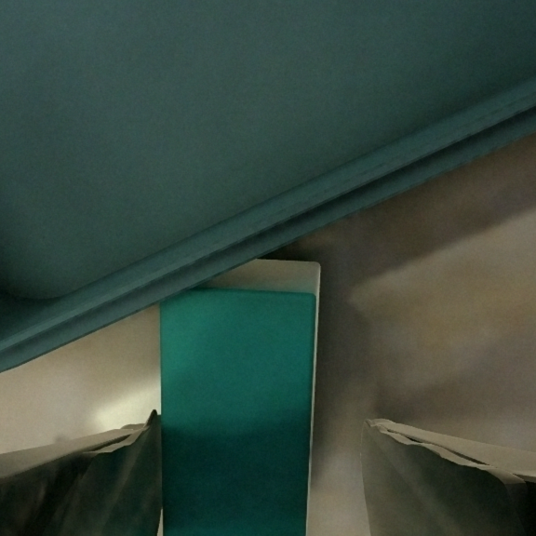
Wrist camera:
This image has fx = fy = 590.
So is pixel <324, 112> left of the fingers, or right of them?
Relative to the end effector, pixel <324, 112> falls on the right.
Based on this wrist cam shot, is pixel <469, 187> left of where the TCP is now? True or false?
False
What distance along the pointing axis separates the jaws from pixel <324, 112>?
The forward offset of pixel <324, 112> from the gripper's fingertips along the gripper's pointing direction is 32 millimeters.
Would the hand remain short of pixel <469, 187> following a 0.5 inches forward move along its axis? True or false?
True
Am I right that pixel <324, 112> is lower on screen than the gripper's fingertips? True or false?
False.
